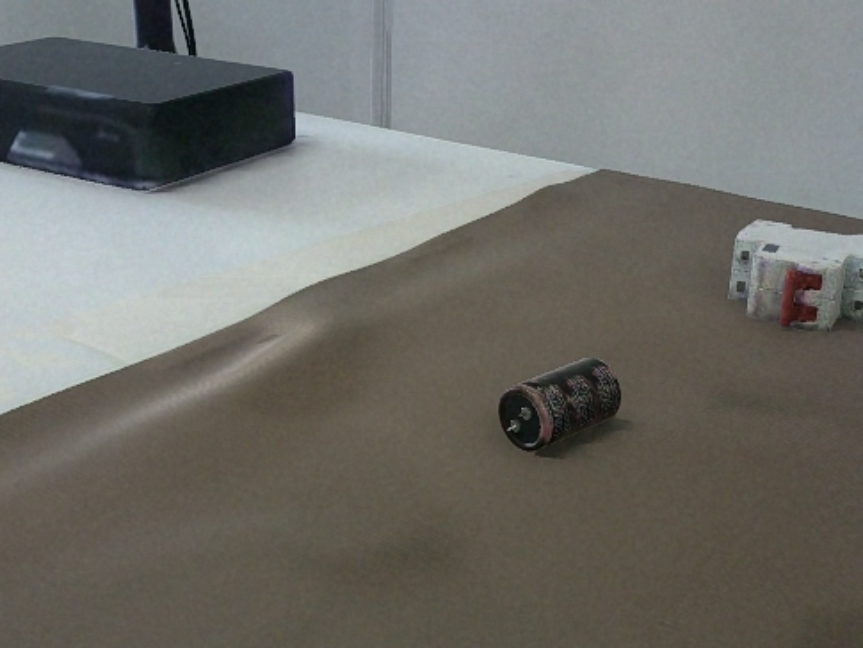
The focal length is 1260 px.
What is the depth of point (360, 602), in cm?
43.5
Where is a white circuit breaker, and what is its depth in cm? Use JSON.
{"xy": [801, 278], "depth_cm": 66.1}
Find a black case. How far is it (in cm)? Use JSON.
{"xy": [82, 125], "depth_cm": 90.4}
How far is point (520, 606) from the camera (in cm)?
43.8
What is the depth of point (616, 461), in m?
0.529
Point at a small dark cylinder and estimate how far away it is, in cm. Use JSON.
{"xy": [579, 399], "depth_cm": 53.7}
